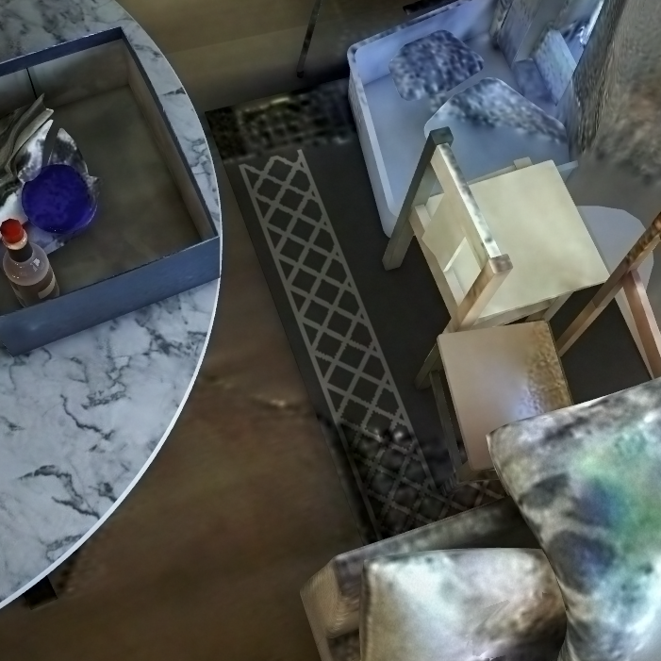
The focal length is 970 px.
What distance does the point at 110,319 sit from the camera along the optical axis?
116.9 centimetres

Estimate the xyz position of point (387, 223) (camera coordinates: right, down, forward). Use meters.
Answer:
(0.119, -0.226, 2.047)

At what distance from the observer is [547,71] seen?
7.309 feet

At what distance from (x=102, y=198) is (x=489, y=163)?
3.484ft

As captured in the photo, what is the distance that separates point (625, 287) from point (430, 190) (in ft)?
1.244

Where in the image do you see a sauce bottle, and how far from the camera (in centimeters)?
[38, 284], 109.3 centimeters

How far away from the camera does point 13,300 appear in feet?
3.821

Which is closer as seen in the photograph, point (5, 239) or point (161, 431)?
point (5, 239)

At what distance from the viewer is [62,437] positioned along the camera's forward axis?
3.657 feet

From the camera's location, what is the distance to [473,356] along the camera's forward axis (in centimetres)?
171.6

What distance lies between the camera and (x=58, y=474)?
1099 millimetres

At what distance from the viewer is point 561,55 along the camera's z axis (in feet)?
7.092

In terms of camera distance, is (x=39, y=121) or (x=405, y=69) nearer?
(x=39, y=121)

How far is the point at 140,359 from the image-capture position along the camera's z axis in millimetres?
1158

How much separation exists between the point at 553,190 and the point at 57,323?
106.9 centimetres

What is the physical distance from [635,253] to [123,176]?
849 millimetres

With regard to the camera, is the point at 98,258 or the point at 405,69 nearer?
the point at 98,258

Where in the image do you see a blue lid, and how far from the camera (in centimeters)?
(53,209), 115.0 centimeters

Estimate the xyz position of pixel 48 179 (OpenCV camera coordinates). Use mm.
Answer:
(-334, -179, 1157)
